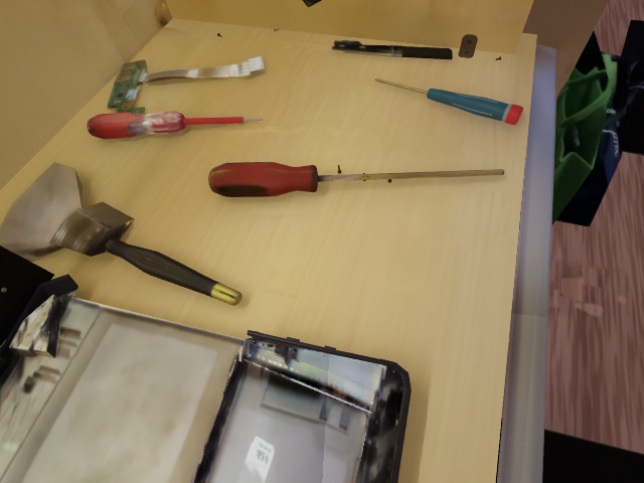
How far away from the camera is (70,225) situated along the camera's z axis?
27.4cm

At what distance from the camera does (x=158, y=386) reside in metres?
0.212

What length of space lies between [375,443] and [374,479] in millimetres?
15

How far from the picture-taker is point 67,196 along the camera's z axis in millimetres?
294

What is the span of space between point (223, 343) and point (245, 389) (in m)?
0.031

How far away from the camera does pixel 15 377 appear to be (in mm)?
223

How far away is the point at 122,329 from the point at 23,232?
0.124 meters

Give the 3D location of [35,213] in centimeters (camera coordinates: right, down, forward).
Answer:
(-22.2, -2.1, 28.5)

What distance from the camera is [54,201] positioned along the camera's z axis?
29.1cm

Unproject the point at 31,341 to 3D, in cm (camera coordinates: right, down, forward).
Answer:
(-17.8, 6.1, 22.6)

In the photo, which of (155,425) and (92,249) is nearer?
(155,425)

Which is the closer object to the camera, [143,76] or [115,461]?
[115,461]

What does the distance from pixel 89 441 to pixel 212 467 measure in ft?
0.237

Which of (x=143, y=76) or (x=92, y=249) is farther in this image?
(x=143, y=76)

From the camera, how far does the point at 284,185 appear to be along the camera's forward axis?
27.7 cm

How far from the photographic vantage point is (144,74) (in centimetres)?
40.2

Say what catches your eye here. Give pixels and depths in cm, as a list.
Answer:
- small dark angle bracket (470, 46): 37.5 cm
- teal screwdriver (514, 115): 30.1 cm
- red screwdriver (118, 125): 33.4 cm
- green board (124, 94): 38.5 cm

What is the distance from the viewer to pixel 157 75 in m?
0.393
